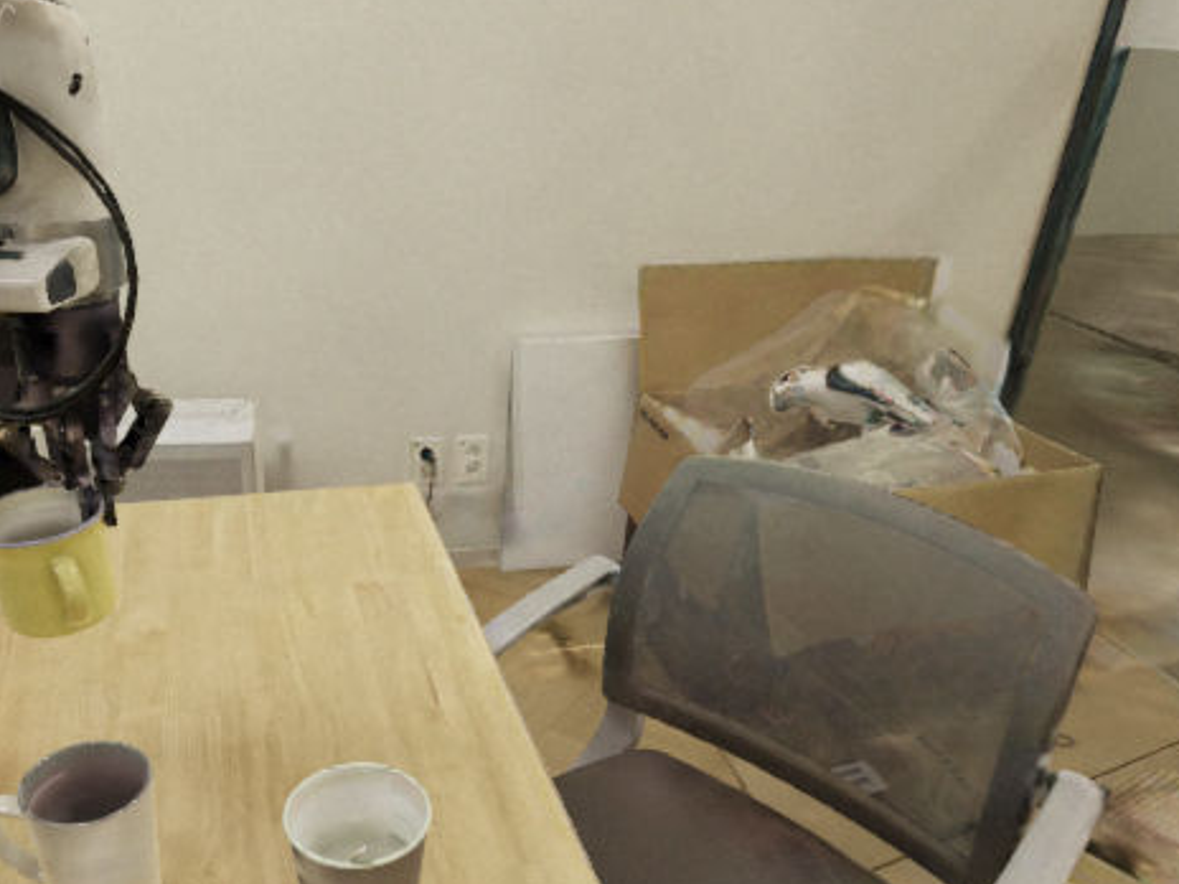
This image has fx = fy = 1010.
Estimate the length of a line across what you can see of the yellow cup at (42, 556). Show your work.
Physical size ≈ 12.2 cm
Edges: (31, 487), (55, 637)
Size in pixels = sqrt((55 - 31)^2 + (637 - 487)^2) = 152 px
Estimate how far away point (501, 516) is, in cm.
249.7
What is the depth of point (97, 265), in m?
0.660
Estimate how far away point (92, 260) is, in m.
0.654
